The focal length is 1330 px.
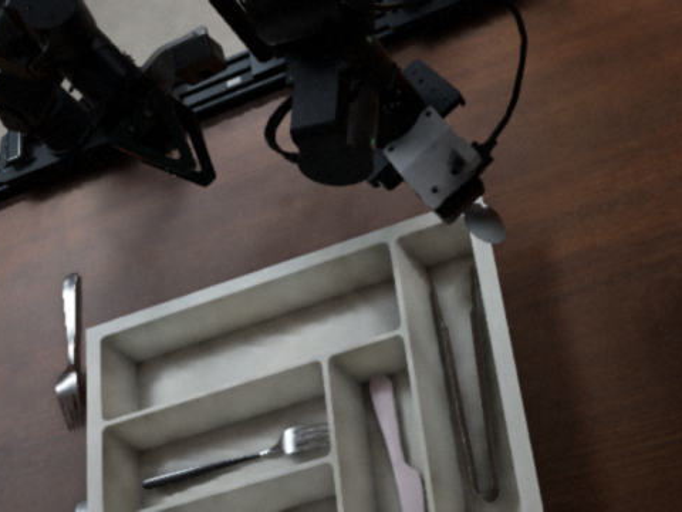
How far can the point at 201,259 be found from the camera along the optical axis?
55.30 inches

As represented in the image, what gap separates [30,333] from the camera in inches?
57.58

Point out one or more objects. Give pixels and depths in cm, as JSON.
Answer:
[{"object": "pale pink knife", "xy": [402, 471], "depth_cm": 117.8}, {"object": "small silver spoon", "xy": [478, 222], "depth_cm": 112.1}]

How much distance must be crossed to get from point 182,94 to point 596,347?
1.936 ft

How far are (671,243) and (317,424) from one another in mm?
362

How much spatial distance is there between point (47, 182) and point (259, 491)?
0.54 meters

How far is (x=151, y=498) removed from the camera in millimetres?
1290

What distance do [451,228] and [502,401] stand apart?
0.622ft

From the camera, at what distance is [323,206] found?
136.6 centimetres

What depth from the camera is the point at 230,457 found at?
1.27 metres

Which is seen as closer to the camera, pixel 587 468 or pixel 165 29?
pixel 587 468

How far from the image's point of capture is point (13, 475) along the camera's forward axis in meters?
1.38

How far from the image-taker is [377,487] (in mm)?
1190

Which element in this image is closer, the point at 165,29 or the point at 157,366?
the point at 157,366

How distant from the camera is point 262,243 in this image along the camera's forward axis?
137.8cm

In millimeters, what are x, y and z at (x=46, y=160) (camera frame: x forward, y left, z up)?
(1528, 339, 110)

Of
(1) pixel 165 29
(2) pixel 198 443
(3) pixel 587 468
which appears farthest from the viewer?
(1) pixel 165 29

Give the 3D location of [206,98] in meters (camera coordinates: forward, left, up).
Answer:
(1.484, 0.150, 0.175)
